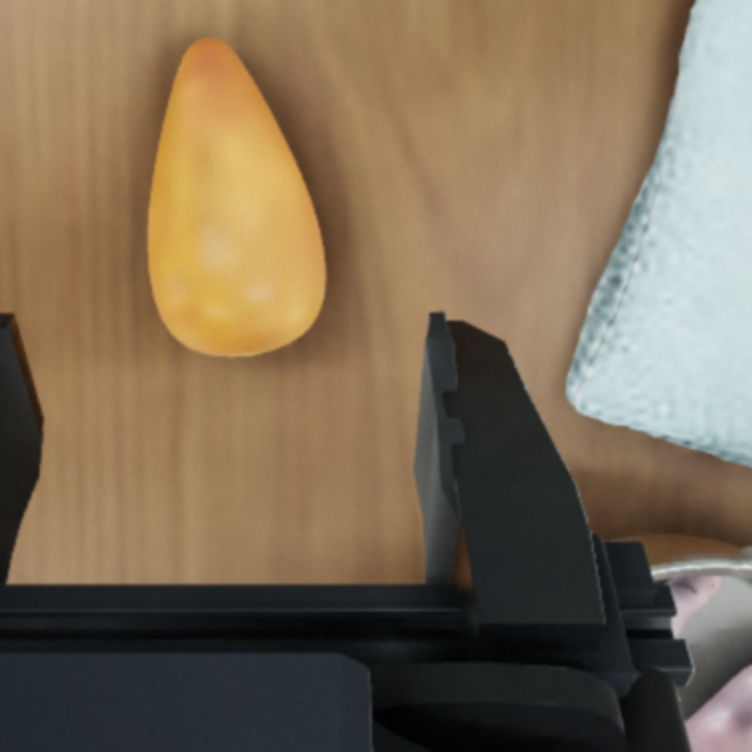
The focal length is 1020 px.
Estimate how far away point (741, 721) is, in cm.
19.7
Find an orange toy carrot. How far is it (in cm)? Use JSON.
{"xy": [220, 151], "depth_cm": 17.4}
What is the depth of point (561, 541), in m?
0.099
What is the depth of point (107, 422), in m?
0.208
